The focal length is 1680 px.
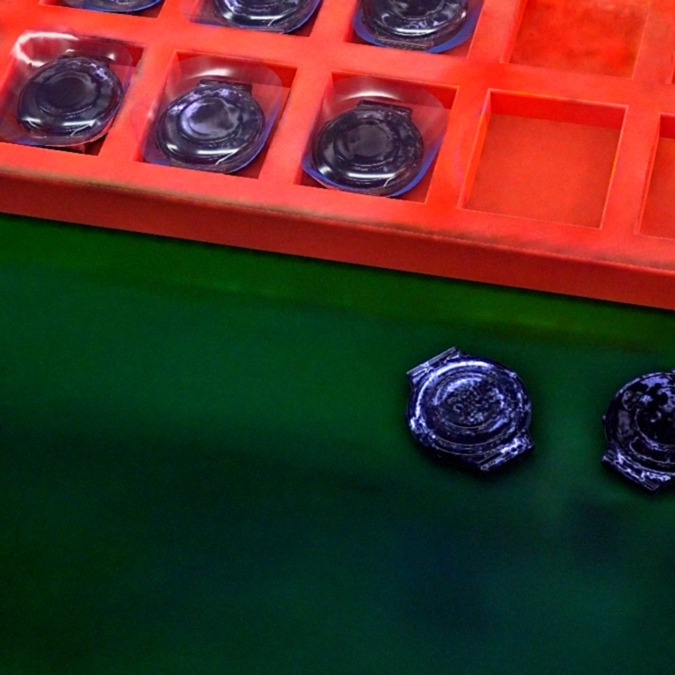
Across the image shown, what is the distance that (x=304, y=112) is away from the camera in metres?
0.719

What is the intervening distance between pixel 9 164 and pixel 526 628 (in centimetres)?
29.6

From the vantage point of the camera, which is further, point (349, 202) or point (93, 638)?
point (349, 202)

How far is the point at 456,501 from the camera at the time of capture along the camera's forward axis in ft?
2.080

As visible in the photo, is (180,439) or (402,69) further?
(402,69)

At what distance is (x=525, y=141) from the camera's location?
0.718m

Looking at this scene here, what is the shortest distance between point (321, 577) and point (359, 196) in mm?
163

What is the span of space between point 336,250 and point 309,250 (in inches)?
0.47

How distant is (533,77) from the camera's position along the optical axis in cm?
71.9

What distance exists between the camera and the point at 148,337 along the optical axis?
2.269 feet

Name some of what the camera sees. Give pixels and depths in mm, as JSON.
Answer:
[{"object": "dark round watch", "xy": [453, 390], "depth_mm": 648}, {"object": "wrapped watch", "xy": [217, 117], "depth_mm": 721}]

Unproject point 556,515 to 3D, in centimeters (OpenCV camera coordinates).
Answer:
(8.2, 6.6, 62.7)

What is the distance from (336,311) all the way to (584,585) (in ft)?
0.516

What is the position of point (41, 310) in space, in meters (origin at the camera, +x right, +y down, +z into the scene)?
(-0.124, -0.011, 0.705)

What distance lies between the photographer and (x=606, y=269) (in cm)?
66.3

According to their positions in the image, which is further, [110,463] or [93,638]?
[110,463]

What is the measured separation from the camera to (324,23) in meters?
0.748

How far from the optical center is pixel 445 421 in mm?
640
